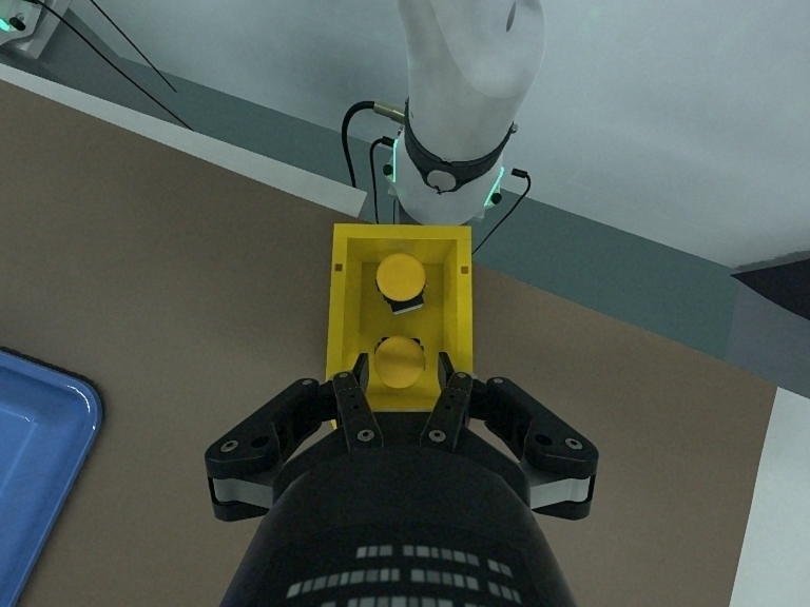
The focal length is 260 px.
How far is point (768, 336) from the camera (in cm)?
103.8
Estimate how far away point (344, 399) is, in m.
0.11
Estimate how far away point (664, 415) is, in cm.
26.6
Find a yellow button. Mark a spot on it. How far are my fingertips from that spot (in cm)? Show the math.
Where the fingertips would meet: pixel (403, 363), depth ≈ 19.3 cm
Yellow button: pixel (393, 360), depth ≈ 19.6 cm
Forward = object depth - fingertip depth = 19.6 - 19.3 = 0.3 cm
Right of the fingertips ≈ -0.7 cm
Down from the fingertips ≈ -0.1 cm
Total distance = sqrt(forward^2 + right^2 + down^2) = sqrt(0.3^2 + (-0.7)^2 + (-0.1)^2) = 0.8 cm
